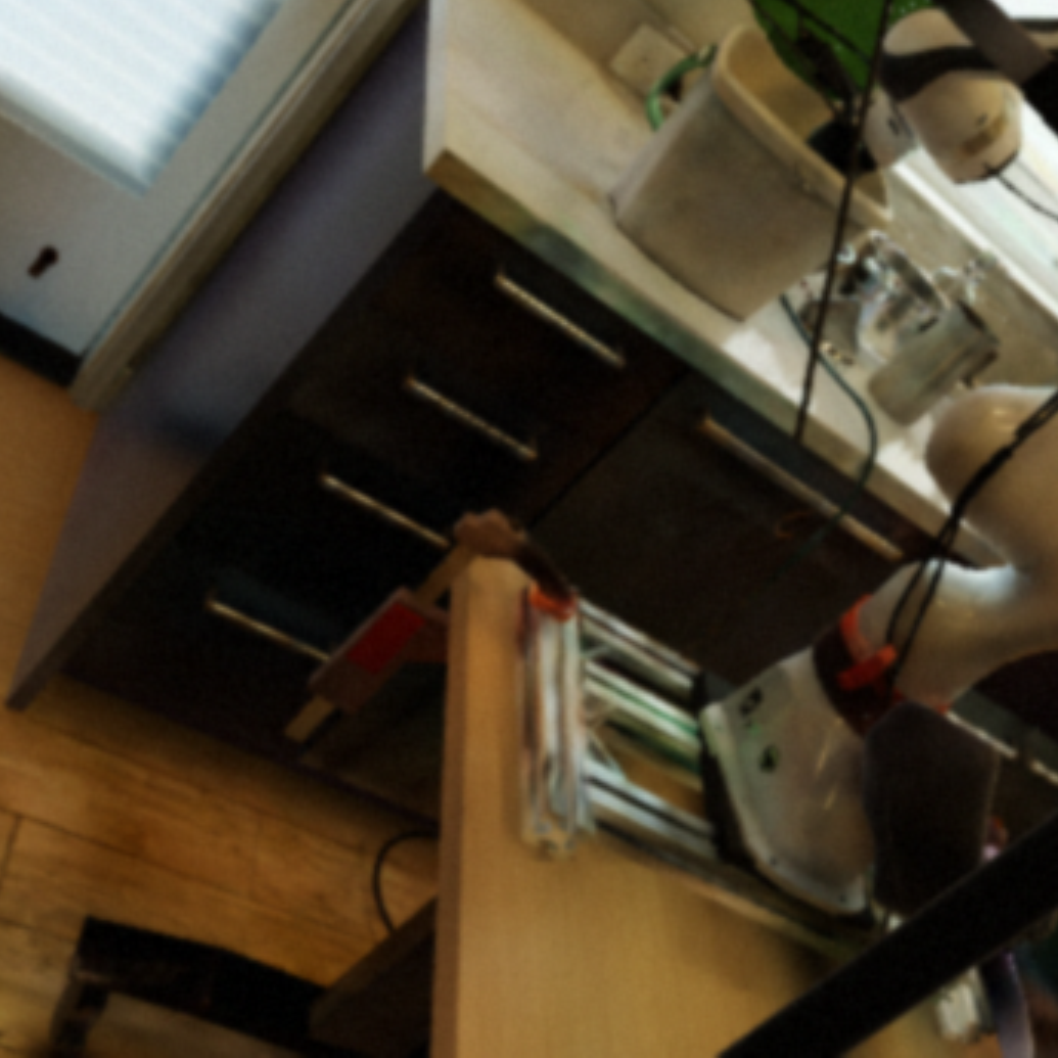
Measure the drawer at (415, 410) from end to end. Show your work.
Actual span ≈ 30.6 cm
Opposite edges: (328, 356), (554, 498)
Span in pixels = √((554 − 328)² + (498 − 356)²) = 267 px
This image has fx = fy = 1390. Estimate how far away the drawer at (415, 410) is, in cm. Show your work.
Depth = focal length × actual span / span in pixels = 1390 × 30.6 / 267 = 159.3 cm
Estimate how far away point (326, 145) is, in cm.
184.4
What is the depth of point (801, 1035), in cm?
64.8
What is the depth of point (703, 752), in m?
1.180
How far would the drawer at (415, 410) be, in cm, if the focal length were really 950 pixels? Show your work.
Depth = focal length × actual span / span in pixels = 950 × 30.6 / 267 = 108.9 cm
